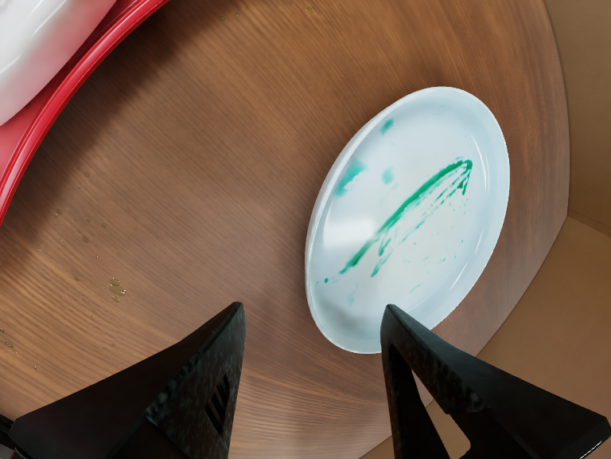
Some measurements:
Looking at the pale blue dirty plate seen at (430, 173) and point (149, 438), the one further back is the pale blue dirty plate seen at (430, 173).
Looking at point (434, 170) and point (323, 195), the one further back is point (434, 170).
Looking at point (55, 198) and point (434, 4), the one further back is point (434, 4).
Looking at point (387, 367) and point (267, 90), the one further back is point (267, 90).
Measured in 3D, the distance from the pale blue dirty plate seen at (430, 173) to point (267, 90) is 11.1 cm.
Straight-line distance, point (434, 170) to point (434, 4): 11.4 cm.
